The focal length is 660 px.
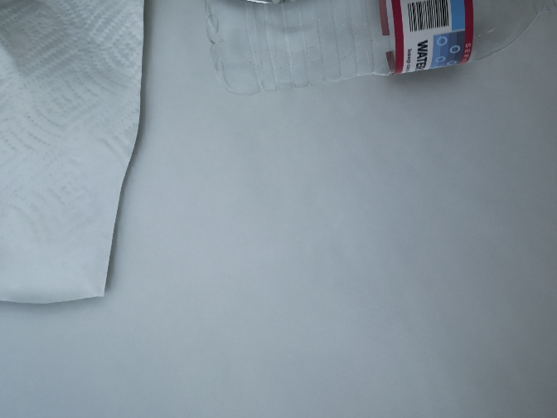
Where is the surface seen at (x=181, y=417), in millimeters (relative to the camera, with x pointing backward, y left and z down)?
(-352, 52, 112)

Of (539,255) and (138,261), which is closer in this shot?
(539,255)

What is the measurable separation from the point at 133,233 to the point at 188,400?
0.099 meters

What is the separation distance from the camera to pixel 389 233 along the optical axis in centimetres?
36.5

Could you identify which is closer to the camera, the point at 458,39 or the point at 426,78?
the point at 458,39

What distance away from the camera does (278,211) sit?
37.5 cm

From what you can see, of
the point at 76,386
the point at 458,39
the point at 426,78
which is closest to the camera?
the point at 458,39

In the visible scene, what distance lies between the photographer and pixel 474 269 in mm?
355

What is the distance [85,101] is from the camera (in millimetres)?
398

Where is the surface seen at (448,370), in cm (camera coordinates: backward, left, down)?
(-34.4, -8.9, 8.5)

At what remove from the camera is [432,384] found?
34.3cm

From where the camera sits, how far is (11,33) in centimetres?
41.1

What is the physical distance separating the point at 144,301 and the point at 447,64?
0.214m

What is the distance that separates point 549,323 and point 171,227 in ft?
0.699

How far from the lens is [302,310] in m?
0.359

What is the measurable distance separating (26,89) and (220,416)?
226 mm

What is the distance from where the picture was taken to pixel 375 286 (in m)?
0.359

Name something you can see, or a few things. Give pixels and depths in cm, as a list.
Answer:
- clear plastic bottle [491,2]: 32.9 cm
